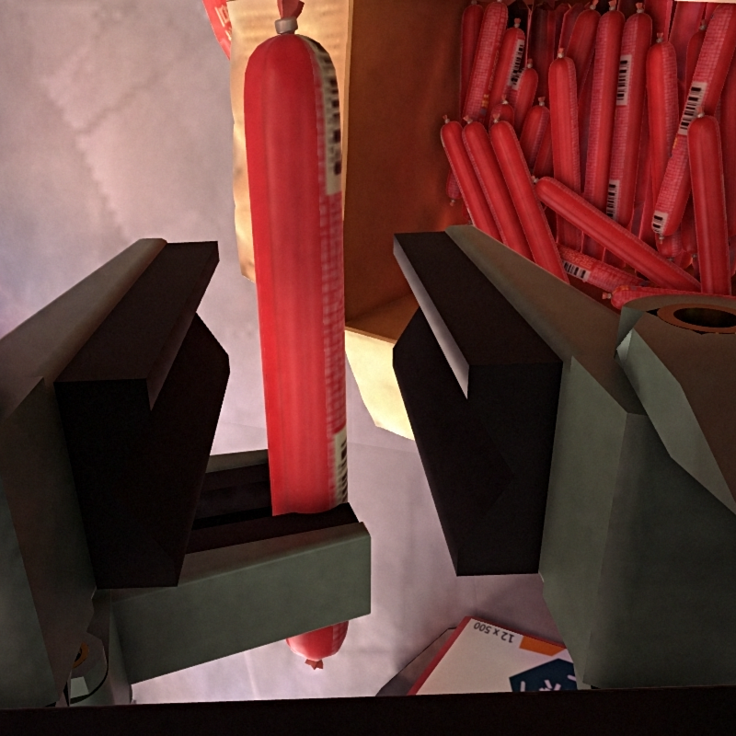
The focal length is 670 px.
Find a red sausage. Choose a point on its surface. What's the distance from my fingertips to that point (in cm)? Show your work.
Where the fingertips would meet: at (308, 308), depth ≈ 10.2 cm
Red sausage: at (288, 107), depth ≈ 11.3 cm
Forward = object depth − fingertip depth = 11.3 − 10.2 = 1.1 cm
Right of the fingertips ≈ -0.3 cm
Down from the fingertips ≈ -3.5 cm
Straight-line distance = √(forward² + right² + down²) = √(1.1² + (-0.3)² + (-3.5)²) = 3.7 cm
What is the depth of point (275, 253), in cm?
12.4
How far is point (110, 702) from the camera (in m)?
0.11
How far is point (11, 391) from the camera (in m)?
0.05
